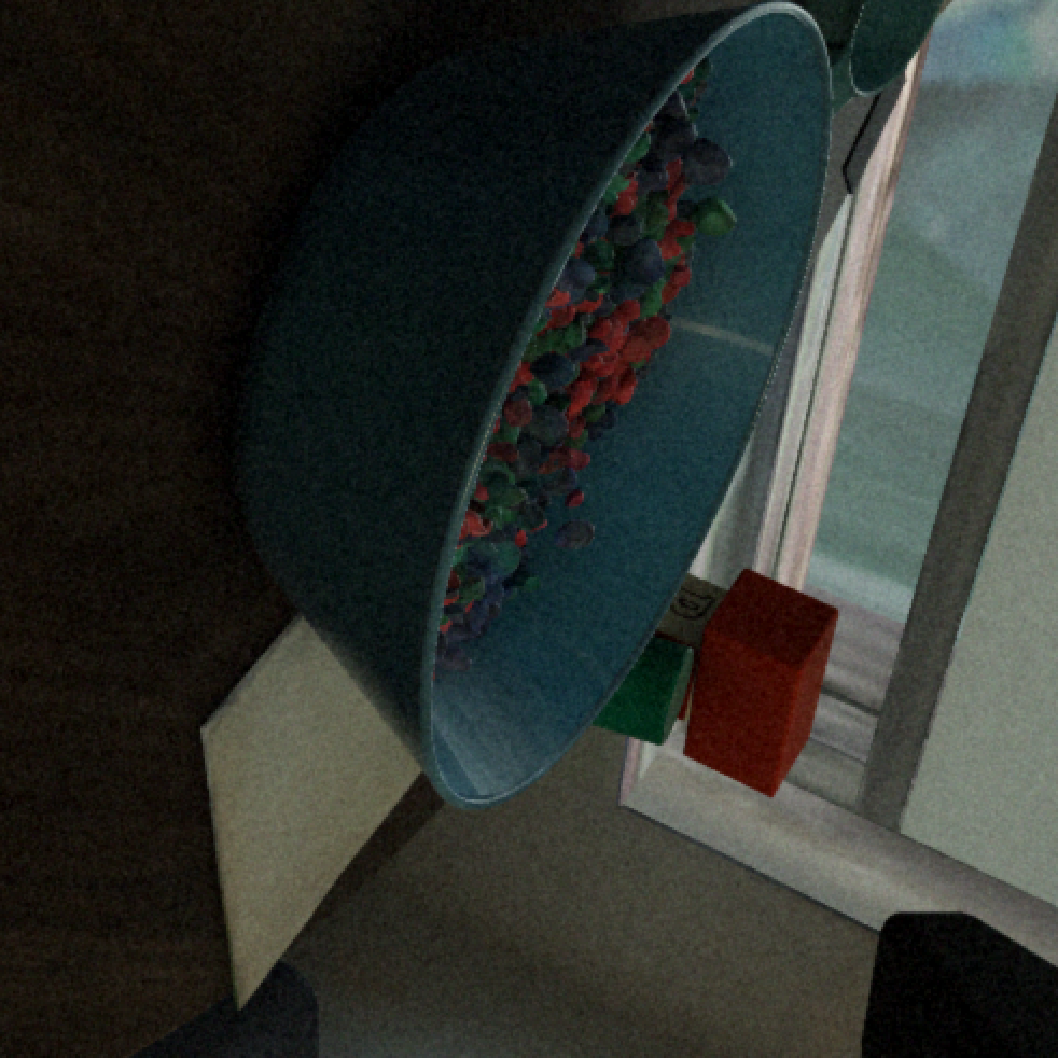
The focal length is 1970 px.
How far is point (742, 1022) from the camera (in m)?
1.811
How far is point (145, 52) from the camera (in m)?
0.321
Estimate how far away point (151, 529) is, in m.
0.384
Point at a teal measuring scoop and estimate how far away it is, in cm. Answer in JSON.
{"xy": [880, 31], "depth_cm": 63.0}
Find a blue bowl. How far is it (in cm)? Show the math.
Position in the image: (391, 298)
Edge pixels: (366, 695), (656, 19)
Size in pixels = √((656 - 366)² + (695 - 19)²) = 736 px
Real size ≈ 13.6 cm
Distance = focal length × real size / size in pixels = 1970 × 13.6 / 736 = 36.4 cm
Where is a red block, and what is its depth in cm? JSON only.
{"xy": [748, 662], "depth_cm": 55.0}
